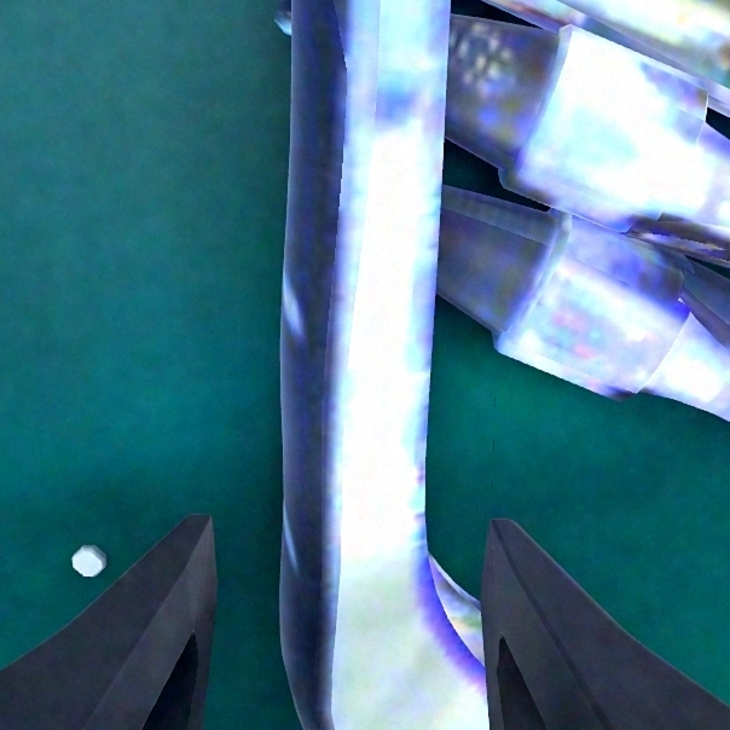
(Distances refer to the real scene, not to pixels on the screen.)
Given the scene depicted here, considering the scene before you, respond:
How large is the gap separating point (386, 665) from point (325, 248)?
57mm

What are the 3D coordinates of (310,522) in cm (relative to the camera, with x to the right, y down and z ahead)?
(-0.7, 1.9, 11.0)

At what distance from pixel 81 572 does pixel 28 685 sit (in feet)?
0.256

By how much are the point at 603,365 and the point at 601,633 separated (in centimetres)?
4.2

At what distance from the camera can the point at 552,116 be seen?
10.4 cm

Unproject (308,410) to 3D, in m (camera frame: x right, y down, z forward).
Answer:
(-0.006, 0.005, 0.104)

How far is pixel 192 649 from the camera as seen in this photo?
0.346 feet

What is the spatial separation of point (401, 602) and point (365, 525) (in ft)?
0.045

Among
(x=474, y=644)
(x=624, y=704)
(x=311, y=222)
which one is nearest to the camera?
(x=624, y=704)

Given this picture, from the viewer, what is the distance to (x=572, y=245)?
0.365 ft

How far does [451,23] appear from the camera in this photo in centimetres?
10.7

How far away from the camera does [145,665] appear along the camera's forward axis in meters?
0.083

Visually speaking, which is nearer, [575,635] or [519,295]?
[575,635]

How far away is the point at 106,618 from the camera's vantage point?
0.083 metres

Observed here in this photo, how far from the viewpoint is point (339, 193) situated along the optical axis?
3.64 inches

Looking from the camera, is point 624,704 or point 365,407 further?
point 365,407

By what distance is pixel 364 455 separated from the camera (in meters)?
0.105
